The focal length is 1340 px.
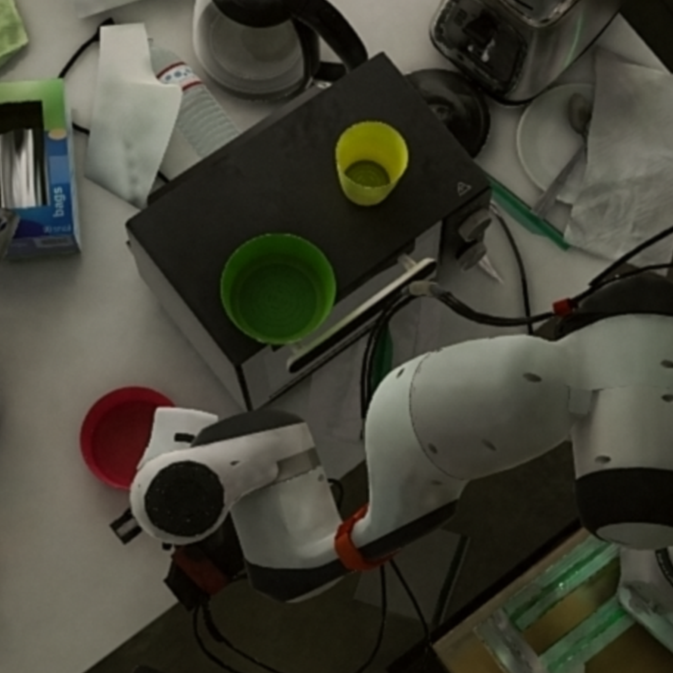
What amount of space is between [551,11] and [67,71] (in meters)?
0.613

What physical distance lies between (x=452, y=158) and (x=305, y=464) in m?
0.432

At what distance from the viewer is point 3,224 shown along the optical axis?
5.198 ft

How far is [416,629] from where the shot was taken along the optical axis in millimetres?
2308

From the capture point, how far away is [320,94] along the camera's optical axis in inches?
59.57

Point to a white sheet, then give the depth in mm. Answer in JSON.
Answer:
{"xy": [656, 189], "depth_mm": 1708}

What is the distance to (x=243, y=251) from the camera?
1422 millimetres

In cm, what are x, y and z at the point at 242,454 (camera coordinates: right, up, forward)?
(-8.5, -10.7, 123.3)

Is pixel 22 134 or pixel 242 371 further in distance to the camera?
pixel 22 134

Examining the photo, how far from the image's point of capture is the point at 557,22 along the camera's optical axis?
158.0cm

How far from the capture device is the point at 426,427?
1056mm

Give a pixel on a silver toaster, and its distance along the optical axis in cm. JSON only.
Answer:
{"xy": [517, 6], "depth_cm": 157.9}

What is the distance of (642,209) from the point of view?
1705 mm

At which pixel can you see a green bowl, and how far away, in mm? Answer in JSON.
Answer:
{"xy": [262, 277], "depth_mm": 1454}

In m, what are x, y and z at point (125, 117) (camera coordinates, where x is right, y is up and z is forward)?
(-0.258, 0.271, 1.666)

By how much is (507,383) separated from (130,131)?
814 millimetres

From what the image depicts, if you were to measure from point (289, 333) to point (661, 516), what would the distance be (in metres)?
0.559

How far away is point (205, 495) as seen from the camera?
3.939 feet

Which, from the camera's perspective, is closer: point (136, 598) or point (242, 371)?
point (242, 371)
